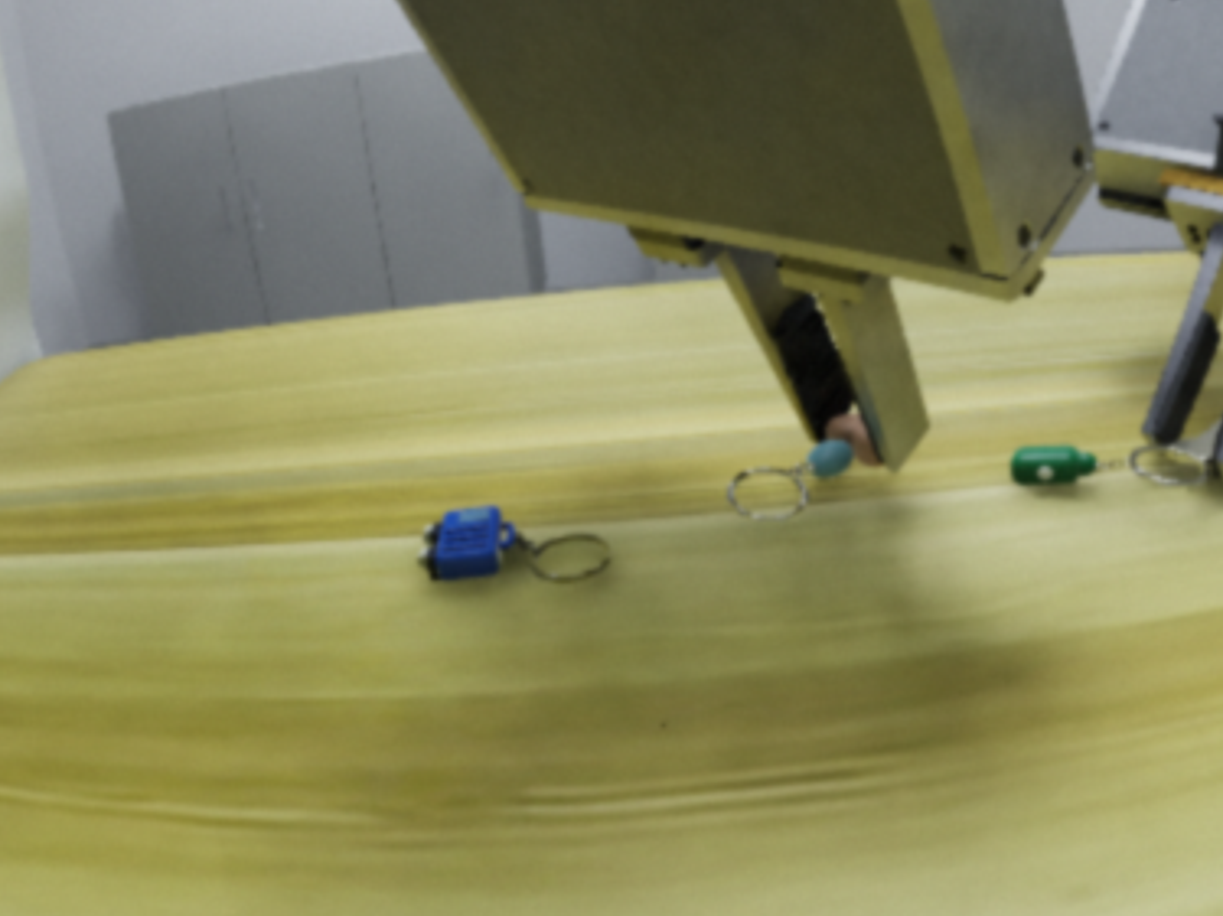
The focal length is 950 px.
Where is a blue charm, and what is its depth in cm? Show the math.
Location: (477, 539)
Edges: (424, 541), (609, 546)
Size in pixels = √((609 − 424)² + (546 − 541)²) = 185 px
Real size ≈ 5.7 cm
Depth = focal length × real size ÷ size in pixels = 950 × 5.7 ÷ 185 = 29.3 cm
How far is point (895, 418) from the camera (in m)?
0.27
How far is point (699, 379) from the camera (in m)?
0.39
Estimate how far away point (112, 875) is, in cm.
17.2
